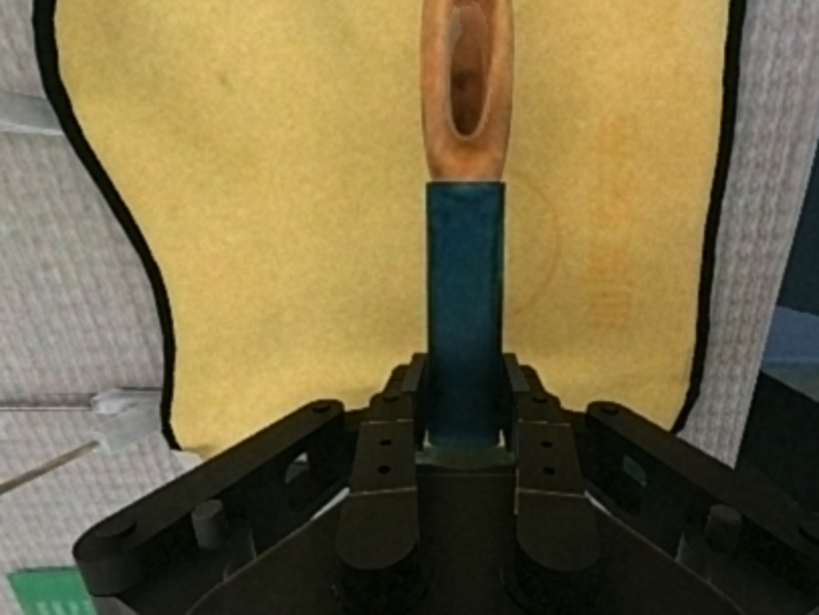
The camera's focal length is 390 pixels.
Measured left/right from the fingertips, the metal folding stand at (146, 420) sits 16 centimeters to the left.
In camera coordinates, the metal folding stand at (146, 420) has a depth of 20 centimeters.
